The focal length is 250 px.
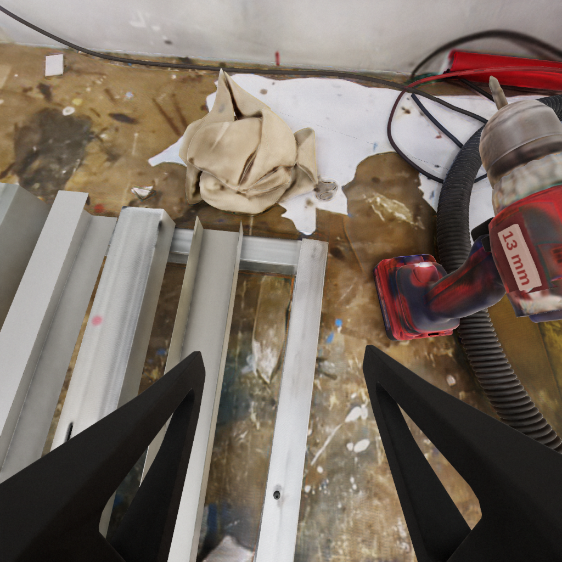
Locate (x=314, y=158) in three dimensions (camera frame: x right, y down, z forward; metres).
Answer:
(0.050, -0.186, 0.380)

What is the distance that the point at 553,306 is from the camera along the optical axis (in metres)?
0.15

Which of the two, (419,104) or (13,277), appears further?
(419,104)

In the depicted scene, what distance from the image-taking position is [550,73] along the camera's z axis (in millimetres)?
456

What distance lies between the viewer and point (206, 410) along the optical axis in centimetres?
27.0

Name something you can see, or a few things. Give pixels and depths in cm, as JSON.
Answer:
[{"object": "red cordless drill", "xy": [529, 141], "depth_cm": 16.5}, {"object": "beige cloth rag", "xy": [243, 150], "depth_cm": 31.4}, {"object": "silver metal bar", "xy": [302, 330], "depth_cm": 29.8}, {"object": "metal stud", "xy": [135, 263], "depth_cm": 27.7}]

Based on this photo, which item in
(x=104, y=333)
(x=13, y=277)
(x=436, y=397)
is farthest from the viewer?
(x=13, y=277)

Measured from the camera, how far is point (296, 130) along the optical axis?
17.52 inches

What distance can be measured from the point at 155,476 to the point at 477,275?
0.26 metres

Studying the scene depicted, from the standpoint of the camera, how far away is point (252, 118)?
317 mm

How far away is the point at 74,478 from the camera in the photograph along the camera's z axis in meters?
0.05

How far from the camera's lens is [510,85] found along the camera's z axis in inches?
18.98

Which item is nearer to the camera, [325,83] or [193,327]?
[193,327]

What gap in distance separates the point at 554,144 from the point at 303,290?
233 millimetres

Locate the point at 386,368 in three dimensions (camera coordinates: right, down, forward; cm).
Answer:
(3.6, 3.0, 8.7)

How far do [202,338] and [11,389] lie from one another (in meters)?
0.17

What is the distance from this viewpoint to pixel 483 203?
0.41 meters

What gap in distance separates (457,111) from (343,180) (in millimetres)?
265
